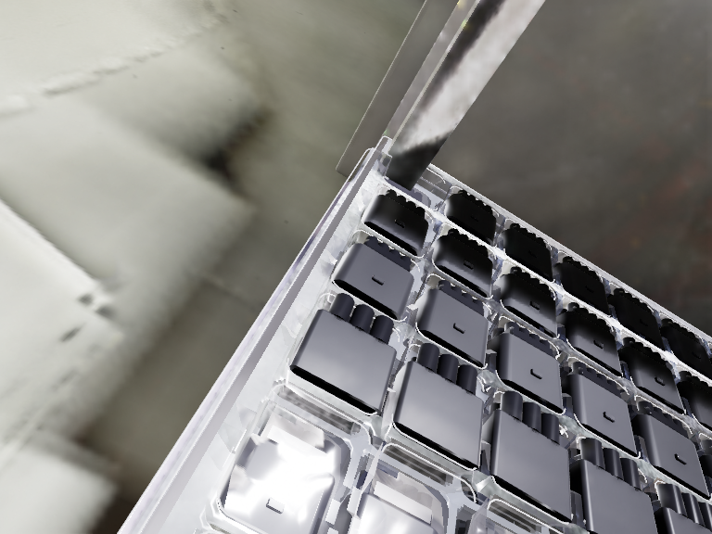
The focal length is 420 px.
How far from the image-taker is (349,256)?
27.1 cm

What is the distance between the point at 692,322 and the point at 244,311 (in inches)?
42.85

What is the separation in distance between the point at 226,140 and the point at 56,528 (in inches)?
33.76

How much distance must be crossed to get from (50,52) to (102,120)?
0.830 ft

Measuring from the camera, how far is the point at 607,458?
257 millimetres

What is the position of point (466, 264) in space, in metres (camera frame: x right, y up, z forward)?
(0.083, 0.002, 0.314)

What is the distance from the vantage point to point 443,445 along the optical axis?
8.35 inches

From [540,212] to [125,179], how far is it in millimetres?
905

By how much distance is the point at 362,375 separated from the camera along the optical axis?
21.7 cm

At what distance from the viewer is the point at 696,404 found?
33.5cm

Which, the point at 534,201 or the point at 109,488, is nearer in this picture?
the point at 109,488

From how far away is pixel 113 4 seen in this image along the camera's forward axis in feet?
4.06

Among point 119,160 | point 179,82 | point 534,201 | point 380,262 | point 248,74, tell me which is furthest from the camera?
point 248,74

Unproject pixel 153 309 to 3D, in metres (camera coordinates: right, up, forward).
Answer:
(-0.342, -0.071, 0.710)

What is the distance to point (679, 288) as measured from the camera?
100.6cm

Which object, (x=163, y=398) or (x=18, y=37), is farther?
(x=18, y=37)

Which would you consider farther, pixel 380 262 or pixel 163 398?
pixel 163 398

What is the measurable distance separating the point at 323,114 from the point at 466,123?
623 mm

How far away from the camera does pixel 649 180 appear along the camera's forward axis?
2.854 feet

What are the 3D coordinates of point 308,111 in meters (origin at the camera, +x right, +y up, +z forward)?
(-0.153, 0.496, 1.342)

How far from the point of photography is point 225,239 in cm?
87.1

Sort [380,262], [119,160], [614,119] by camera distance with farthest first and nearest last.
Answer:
[119,160], [614,119], [380,262]

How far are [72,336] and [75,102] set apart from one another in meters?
0.59
